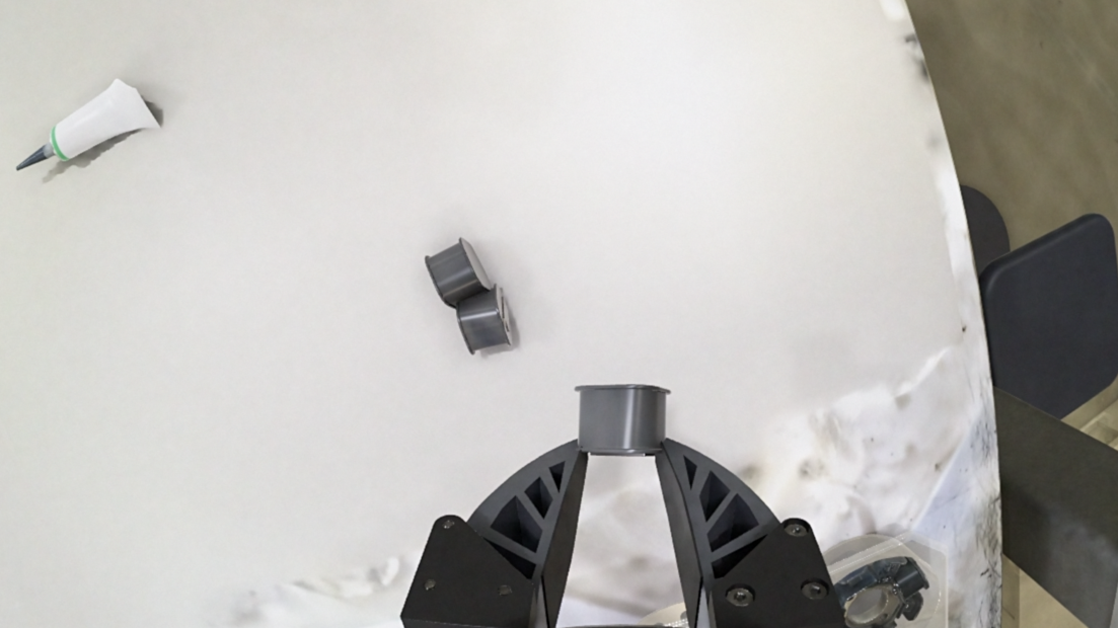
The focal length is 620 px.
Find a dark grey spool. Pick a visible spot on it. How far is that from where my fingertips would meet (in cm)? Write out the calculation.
Where the fingertips would meet: pixel (622, 431), depth ≈ 18.6 cm
Dark grey spool: pixel (610, 424), depth ≈ 17.4 cm
Ahead = object depth − fingertip depth = 17.4 − 18.6 = -1.2 cm
Right of the fingertips ≈ -0.3 cm
Down from the fingertips ≈ -0.5 cm
Distance = √(ahead² + right² + down²) = √((-1.2)² + (-0.3)² + (-0.5)²) = 1.3 cm
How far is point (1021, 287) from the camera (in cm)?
74.4
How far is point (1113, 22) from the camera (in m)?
1.207
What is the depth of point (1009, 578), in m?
1.328
